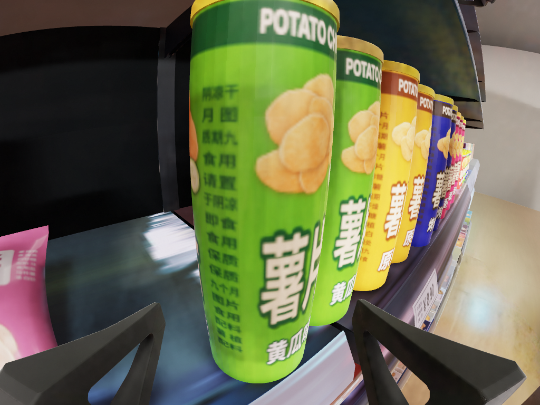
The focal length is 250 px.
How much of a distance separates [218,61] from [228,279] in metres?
0.091

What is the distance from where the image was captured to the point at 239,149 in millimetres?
89

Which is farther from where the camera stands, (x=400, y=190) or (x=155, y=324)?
(x=400, y=190)

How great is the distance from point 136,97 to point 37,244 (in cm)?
27.9

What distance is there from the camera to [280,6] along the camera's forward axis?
2.83 inches

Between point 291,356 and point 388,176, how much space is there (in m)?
0.154

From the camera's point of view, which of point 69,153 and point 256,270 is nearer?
point 256,270

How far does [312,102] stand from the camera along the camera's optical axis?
8.9 cm

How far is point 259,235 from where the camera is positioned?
0.100 m

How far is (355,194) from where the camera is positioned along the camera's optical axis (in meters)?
0.154

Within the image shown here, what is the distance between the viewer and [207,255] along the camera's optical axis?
11.3 centimetres

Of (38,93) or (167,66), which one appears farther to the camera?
(167,66)

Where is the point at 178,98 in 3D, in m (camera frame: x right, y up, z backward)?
(-0.153, 0.174, -0.382)

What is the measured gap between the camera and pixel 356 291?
23.0 centimetres

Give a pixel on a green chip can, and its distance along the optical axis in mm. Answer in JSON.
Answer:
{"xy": [275, 190], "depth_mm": 94}

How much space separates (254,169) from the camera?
0.299 ft

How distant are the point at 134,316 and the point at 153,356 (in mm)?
22

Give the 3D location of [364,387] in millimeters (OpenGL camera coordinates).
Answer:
(174, -342, -361)
